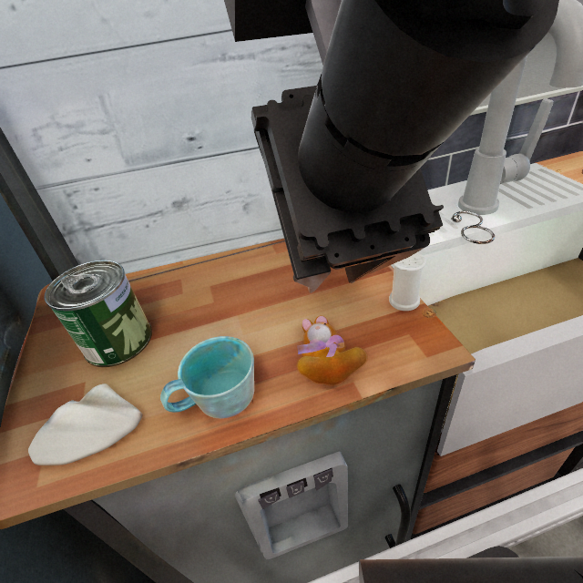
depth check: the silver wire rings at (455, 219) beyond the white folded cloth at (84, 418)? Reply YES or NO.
YES

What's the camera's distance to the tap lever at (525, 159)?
18.6 inches

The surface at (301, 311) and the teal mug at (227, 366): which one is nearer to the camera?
the teal mug at (227, 366)

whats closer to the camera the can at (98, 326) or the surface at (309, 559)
the can at (98, 326)

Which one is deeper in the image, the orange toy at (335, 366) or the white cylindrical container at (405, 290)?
the white cylindrical container

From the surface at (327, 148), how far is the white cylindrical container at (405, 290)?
9.0 inches

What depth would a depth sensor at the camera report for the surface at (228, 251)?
19.1 inches

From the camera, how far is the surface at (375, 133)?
5.2 inches

